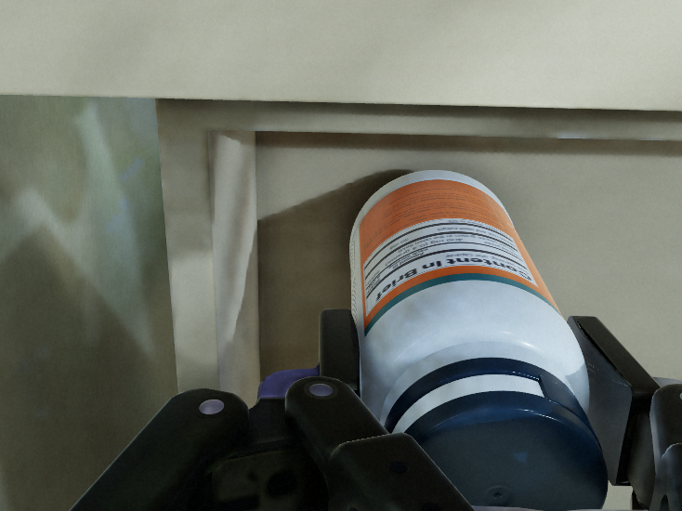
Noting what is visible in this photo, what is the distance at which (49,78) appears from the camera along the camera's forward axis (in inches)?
3.74

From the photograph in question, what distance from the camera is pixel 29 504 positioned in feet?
1.223

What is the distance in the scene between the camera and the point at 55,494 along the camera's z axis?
40.8 cm

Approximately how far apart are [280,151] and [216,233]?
0.087 m

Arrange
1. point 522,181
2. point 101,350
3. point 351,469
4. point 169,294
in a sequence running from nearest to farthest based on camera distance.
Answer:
point 351,469
point 522,181
point 101,350
point 169,294

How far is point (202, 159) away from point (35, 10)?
0.037 meters

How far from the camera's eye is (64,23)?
0.092 meters

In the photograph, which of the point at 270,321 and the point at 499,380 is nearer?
the point at 499,380

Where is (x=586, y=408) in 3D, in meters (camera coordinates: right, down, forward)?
(0.050, 0.031, 0.143)

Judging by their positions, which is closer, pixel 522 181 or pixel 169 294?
pixel 522 181

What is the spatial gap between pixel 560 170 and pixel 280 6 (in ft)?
0.488

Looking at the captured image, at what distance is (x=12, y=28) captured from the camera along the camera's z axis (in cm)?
9.2

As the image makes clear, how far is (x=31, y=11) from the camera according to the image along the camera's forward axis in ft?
0.300

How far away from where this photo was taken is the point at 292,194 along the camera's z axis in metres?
0.221

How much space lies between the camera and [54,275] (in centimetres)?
39.8

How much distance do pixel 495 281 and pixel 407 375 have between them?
0.028m

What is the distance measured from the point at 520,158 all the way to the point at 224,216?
110 millimetres

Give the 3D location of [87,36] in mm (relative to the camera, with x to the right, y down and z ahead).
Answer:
(-33, -29, 93)

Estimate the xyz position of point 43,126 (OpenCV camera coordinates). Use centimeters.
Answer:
(-16.0, -6.9, 37.7)

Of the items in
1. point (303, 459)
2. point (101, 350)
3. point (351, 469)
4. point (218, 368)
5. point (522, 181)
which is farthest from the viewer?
point (101, 350)

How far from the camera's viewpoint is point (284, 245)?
8.97 inches

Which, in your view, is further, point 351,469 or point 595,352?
point 595,352

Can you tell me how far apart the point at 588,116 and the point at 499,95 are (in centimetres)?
3.0
